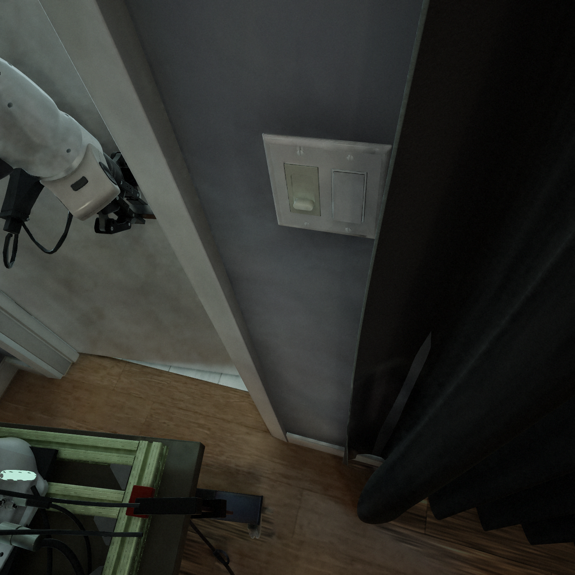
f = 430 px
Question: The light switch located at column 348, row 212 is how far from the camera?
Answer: about 43.3 cm

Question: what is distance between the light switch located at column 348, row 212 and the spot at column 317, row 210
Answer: about 3.5 cm

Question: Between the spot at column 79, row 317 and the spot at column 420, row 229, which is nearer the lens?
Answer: the spot at column 420, row 229

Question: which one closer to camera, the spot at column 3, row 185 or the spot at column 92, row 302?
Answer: the spot at column 3, row 185

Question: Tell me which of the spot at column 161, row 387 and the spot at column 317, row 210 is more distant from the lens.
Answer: the spot at column 161, row 387

